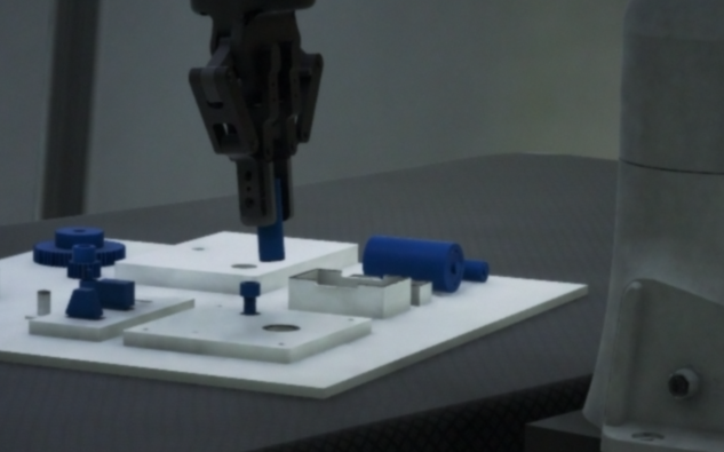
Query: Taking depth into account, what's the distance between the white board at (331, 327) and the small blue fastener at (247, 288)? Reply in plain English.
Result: The small blue fastener at (247, 288) lies at a distance from the white board at (331, 327) of about 0.2 ft.
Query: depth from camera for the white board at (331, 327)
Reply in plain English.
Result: Looking through the camera, the white board at (331, 327) is about 6.1 ft away.
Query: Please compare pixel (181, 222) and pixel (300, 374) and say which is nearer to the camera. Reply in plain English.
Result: When pixel (181, 222) and pixel (300, 374) are compared by distance to the camera, the closer is pixel (300, 374).
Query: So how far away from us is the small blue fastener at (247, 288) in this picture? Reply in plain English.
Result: The camera is separated from the small blue fastener at (247, 288) by 6.3 ft.
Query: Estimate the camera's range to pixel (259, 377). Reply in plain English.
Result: The picture puts pixel (259, 377) at a depth of 5.8 ft.
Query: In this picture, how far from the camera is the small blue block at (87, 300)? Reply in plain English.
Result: As far as I can tell, the small blue block at (87, 300) is 6.2 ft from the camera.
